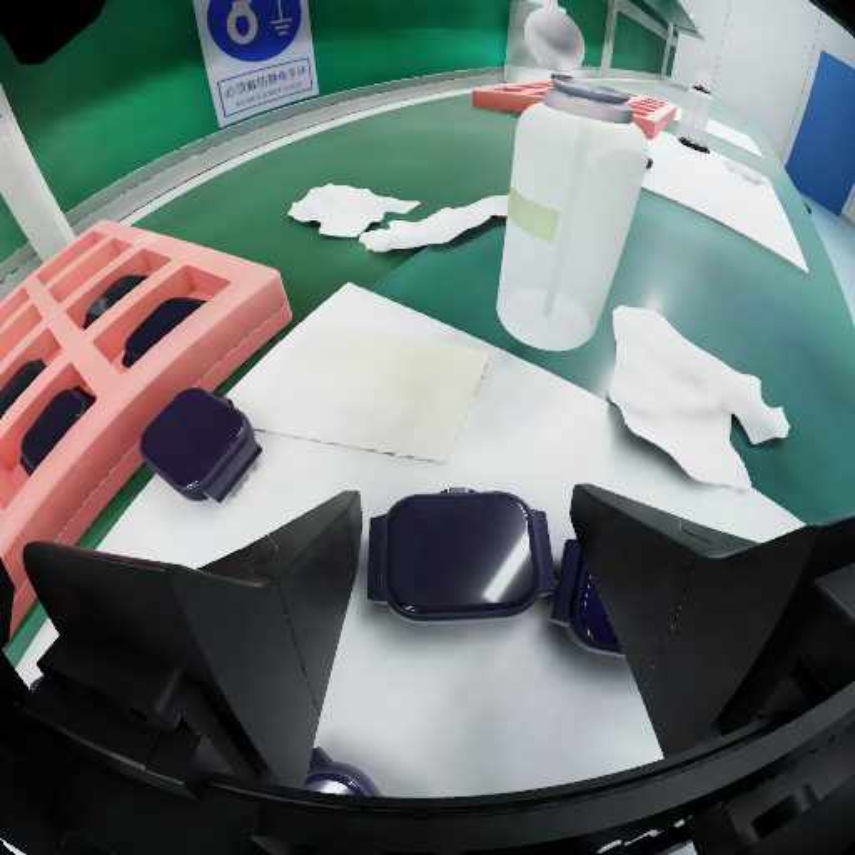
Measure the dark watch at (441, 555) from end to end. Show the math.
True span ~ 6.1 cm
Edge pixels: (367, 558), (551, 551)
Apparent span = sqrt((551 - 367)**2 + (558 - 551)**2) = 184 px
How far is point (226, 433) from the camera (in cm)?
15.1
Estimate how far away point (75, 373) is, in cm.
18.5
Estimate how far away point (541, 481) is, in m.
0.154
